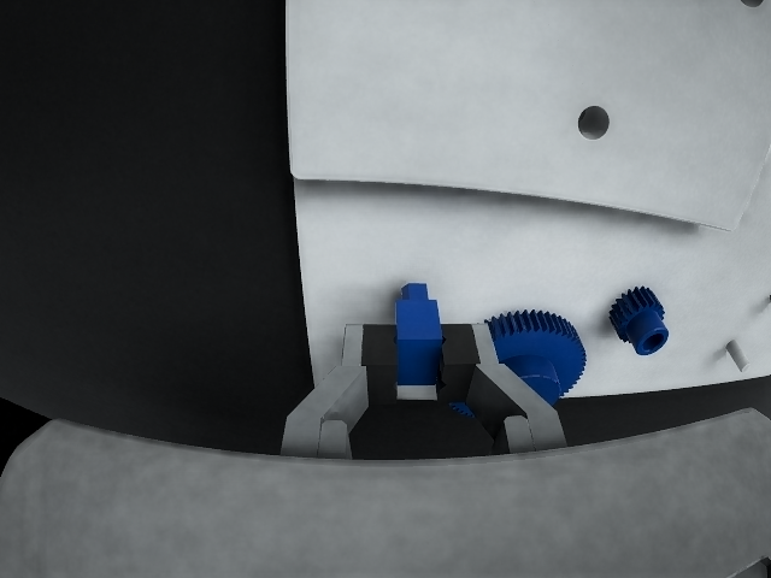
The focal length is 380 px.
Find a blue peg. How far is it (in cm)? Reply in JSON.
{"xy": [423, 357], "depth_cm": 10.5}
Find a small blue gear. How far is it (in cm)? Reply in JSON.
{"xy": [641, 306], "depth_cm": 12.3}
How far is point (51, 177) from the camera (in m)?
0.11
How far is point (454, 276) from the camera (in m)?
0.13
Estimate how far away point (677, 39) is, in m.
0.06
